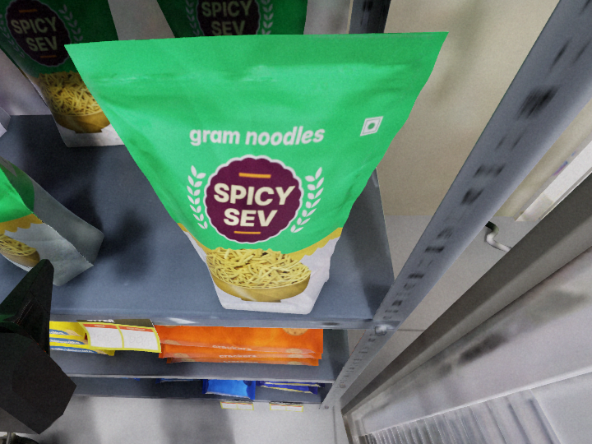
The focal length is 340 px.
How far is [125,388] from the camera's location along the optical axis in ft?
3.263

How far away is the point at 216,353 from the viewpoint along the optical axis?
0.638 m

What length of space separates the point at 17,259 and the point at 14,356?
29.1cm

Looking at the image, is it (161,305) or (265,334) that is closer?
(161,305)

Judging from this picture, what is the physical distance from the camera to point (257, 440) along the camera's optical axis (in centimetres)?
104.1

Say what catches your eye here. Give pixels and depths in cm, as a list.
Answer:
- price tag (146, 335): 41.2 cm
- green snack bag (252, 125): 21.5 cm

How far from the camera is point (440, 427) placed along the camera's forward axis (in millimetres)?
512

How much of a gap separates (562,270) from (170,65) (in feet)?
0.937

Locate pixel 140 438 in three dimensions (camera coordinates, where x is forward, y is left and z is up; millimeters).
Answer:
(1025, 496, -685)

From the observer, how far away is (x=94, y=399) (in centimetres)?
108.0

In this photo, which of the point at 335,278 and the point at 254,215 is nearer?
the point at 254,215

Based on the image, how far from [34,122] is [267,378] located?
668mm

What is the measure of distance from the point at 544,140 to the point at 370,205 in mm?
301

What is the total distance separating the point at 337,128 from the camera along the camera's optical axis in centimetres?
21.9

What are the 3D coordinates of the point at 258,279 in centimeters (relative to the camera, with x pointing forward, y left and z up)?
(32.5, 3.8, -5.5)

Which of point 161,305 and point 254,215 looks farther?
point 161,305

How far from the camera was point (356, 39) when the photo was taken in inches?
7.16

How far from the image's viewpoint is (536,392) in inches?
12.97
